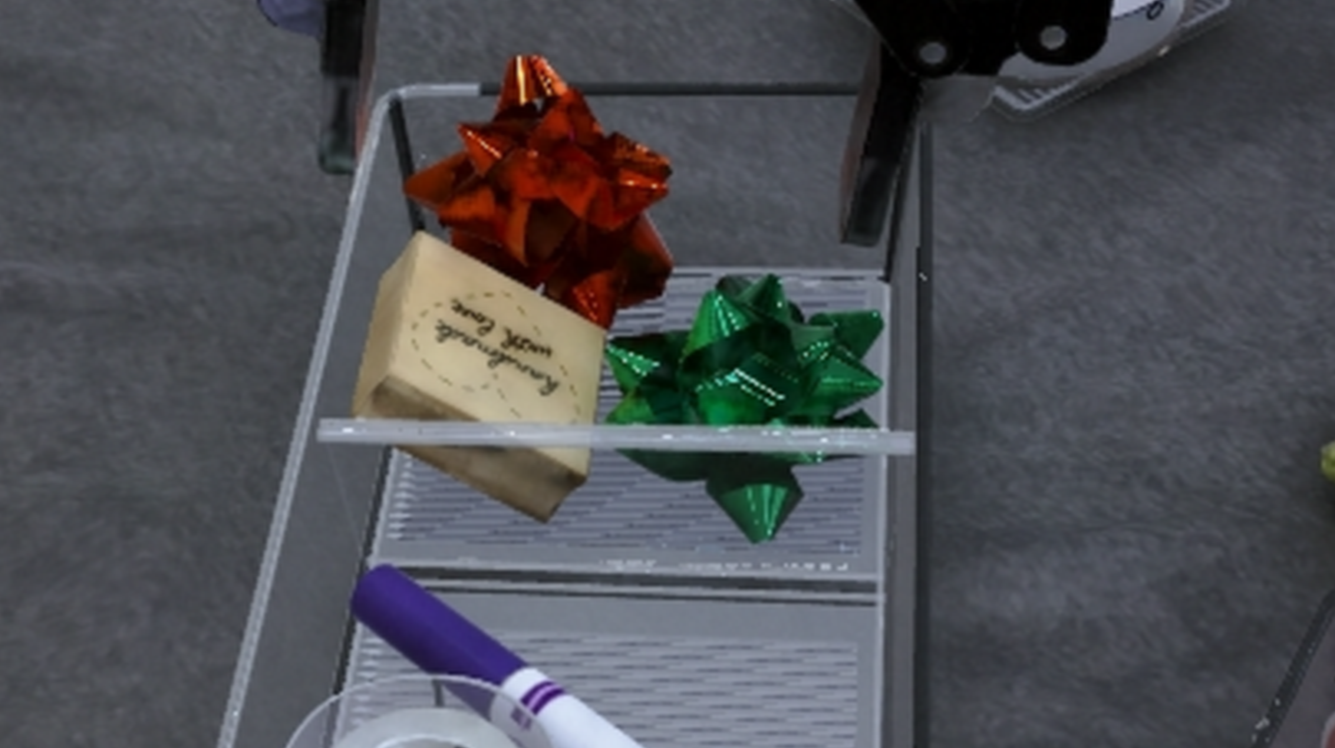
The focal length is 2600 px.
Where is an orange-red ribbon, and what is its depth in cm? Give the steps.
Position in the image: (575, 238)
Endpoints: (461, 125), (665, 287)
Apparent size = sqrt((665 - 461)**2 + (287 - 125)**2) = 260 px
Real size ~ 6.1 cm
Distance from the camera = focal length * real size / apparent size = 2600 * 6.1 / 260 = 61.0 cm
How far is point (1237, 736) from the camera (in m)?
0.525
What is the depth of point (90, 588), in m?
0.592
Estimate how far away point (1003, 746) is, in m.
0.531
